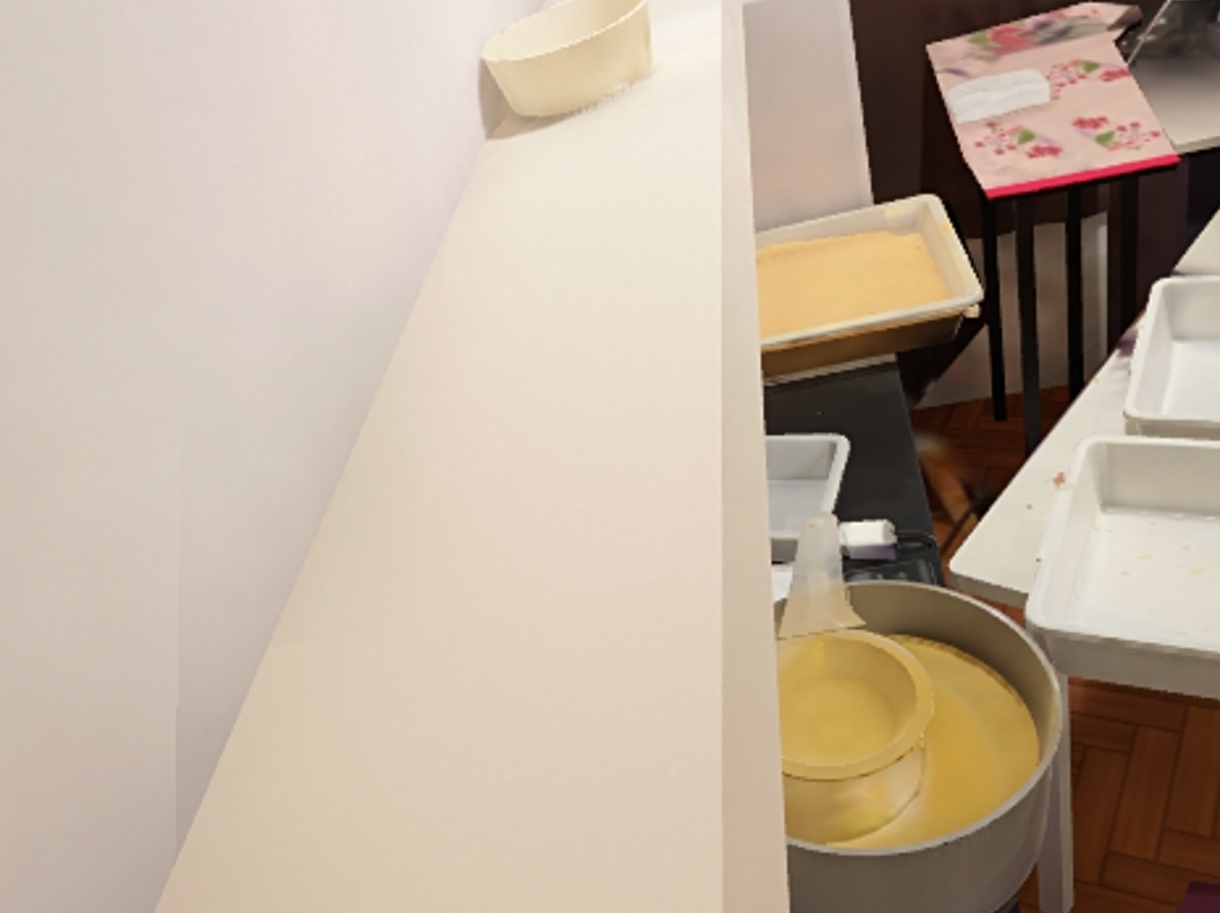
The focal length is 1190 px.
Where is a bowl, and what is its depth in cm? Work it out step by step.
Position in the image: (531, 74)
Edges: (498, 84), (650, 23)
Apparent size = sqrt((650 - 498)**2 + (84 - 23)**2) = 164 px
Actual size ~ 17.2 cm
Distance = focal length * actual size / apparent size = 1190 * 17.2 / 164 = 124.8 cm
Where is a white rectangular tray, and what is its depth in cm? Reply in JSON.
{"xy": [861, 342], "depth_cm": 165.9}
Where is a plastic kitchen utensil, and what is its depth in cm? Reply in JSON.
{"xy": [854, 683], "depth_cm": 106.8}
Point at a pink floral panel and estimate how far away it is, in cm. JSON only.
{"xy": [1100, 137], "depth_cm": 187.6}
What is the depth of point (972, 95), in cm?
204.3
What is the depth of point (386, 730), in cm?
59.0
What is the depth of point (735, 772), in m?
0.519
